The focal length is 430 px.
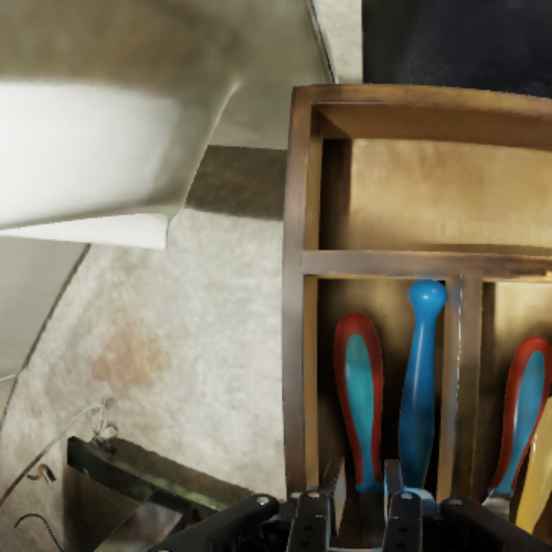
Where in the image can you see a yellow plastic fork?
(548, 427)

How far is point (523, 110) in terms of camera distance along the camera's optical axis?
146 millimetres

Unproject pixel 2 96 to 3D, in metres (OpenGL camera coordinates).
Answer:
(-0.130, 0.083, -0.162)

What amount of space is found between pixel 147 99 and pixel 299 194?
0.108m

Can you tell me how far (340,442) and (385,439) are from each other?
0.072 ft

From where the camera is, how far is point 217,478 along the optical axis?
951 mm

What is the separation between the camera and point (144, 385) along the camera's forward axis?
995 millimetres

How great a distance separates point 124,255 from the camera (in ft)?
3.300

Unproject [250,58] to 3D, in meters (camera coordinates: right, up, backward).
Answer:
(-0.022, 0.138, -0.253)

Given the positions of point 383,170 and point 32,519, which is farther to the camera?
point 32,519

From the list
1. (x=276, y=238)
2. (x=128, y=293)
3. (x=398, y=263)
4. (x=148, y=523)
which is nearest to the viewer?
(x=398, y=263)

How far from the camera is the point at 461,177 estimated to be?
18.9 cm

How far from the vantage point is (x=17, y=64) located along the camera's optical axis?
0.160 metres

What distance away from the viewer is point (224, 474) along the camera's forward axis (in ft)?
3.103

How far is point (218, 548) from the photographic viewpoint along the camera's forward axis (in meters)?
0.124

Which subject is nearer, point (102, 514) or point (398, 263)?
point (398, 263)

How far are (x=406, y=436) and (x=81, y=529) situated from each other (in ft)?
4.298

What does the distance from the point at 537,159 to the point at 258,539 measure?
0.215 m
